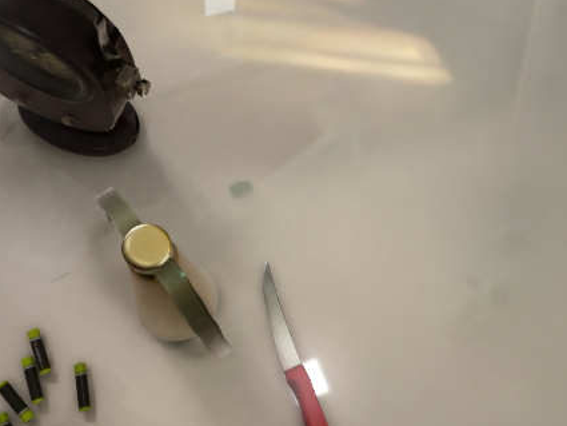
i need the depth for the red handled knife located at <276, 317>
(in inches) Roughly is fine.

21 inches

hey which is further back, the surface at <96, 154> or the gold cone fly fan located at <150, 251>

The surface at <96, 154>

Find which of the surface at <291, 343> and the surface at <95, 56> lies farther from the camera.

The surface at <291, 343>

